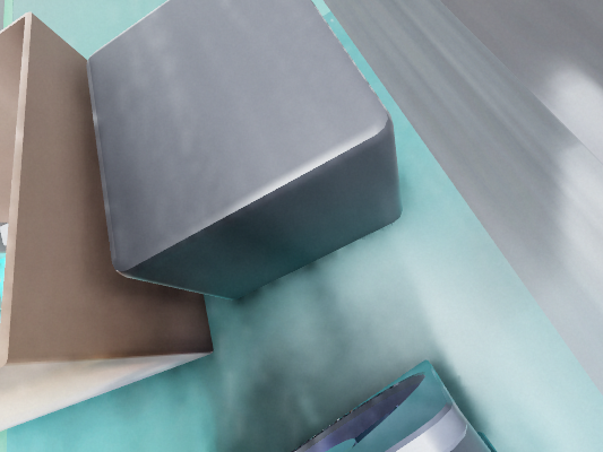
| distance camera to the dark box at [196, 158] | 0.13 meters |
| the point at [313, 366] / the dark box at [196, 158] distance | 0.12 meters |
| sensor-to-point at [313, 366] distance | 0.18 meters |
